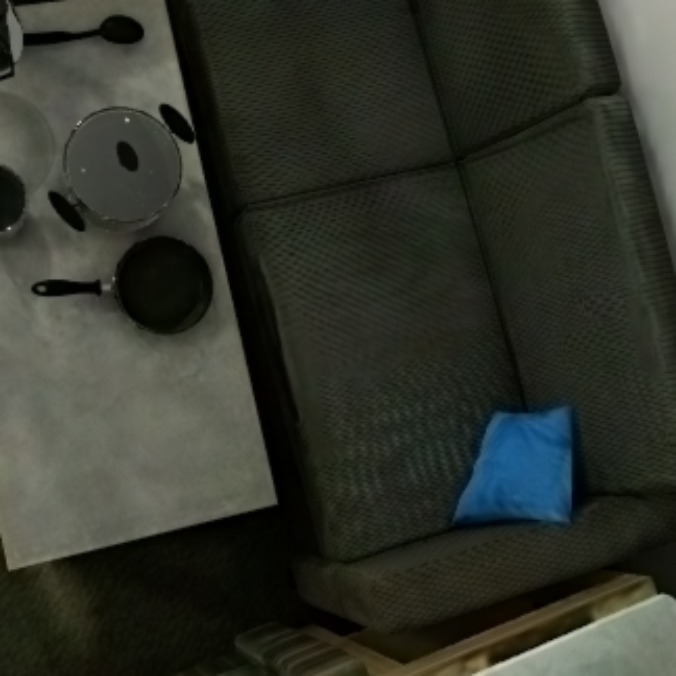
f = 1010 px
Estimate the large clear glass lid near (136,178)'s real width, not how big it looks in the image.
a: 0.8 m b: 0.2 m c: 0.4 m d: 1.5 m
b

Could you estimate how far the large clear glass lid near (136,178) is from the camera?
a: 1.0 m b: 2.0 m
b

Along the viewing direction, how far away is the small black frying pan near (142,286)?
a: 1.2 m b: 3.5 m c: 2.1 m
c

